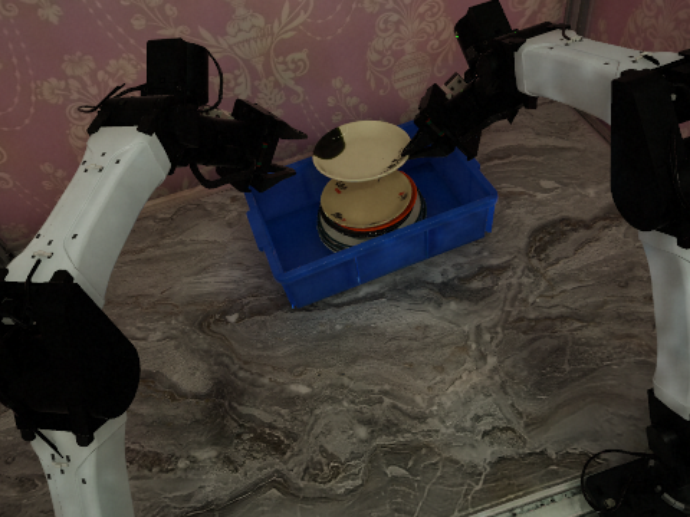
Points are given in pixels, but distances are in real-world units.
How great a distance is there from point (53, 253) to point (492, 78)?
480 millimetres

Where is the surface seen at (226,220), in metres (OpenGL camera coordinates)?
(-0.223, 0.071, -1.043)

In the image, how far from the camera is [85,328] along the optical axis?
407mm

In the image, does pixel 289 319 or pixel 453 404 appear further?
pixel 289 319

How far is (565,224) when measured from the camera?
2.989 ft

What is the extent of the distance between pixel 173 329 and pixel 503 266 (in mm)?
537

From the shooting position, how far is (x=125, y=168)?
484mm

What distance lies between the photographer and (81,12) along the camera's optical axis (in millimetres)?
840

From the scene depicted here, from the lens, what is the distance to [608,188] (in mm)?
946

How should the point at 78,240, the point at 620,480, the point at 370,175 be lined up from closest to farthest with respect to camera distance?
the point at 78,240, the point at 620,480, the point at 370,175

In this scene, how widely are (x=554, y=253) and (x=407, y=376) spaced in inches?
12.29

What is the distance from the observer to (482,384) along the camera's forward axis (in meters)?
0.76

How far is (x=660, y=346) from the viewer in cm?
53.9

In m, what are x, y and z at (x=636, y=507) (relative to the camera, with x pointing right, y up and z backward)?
(0.319, -0.274, -0.615)

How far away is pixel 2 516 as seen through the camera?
29.10 inches

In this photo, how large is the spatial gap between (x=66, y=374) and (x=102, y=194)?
0.484ft

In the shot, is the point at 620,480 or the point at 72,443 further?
the point at 620,480

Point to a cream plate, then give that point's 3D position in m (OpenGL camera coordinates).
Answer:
[354, 158], at (0.014, 0.153, -0.856)
